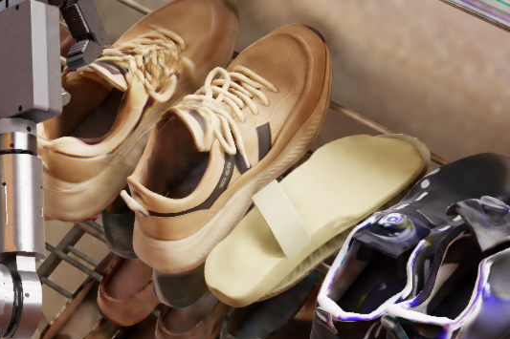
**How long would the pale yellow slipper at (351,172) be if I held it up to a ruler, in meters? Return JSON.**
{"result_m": 0.24}

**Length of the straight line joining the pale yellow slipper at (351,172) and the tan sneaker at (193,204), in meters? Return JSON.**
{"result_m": 0.16}

